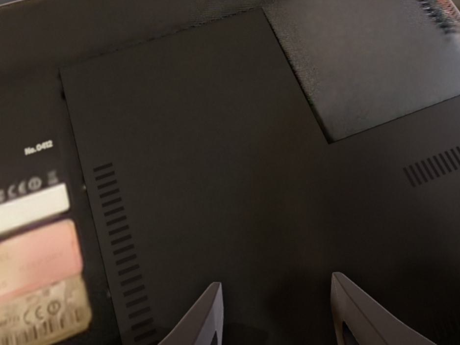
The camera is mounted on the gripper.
[INFO] the surface at x=89, y=35 or the surface at x=297, y=172 closer to end-of-arm tool: the surface at x=297, y=172
[INFO] sideways move to the surface at x=394, y=301: 48 mm to the right
[INFO] Image up/down needed from the tool axis for the surface at x=394, y=301: down
